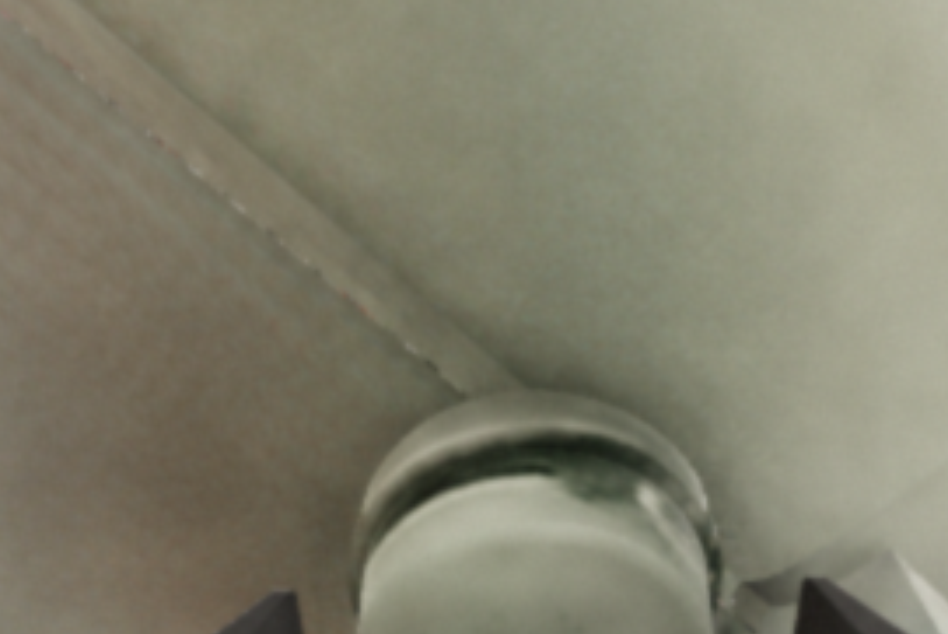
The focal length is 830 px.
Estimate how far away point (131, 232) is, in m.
0.10
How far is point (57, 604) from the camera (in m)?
0.13
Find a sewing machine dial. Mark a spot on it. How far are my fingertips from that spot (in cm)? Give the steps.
Where the fingertips would meet: at (547, 623), depth ≈ 11.2 cm
Sewing machine dial: at (582, 583), depth ≈ 9.8 cm
Forward = object depth − fingertip depth = 9.8 − 11.2 = -1.4 cm
Right of the fingertips ≈ 0.4 cm
Down from the fingertips ≈ -0.9 cm
Total distance = √(forward² + right² + down²) = √((-1.4)² + 0.4² + (-0.9)²) = 1.7 cm
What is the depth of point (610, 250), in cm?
10.6
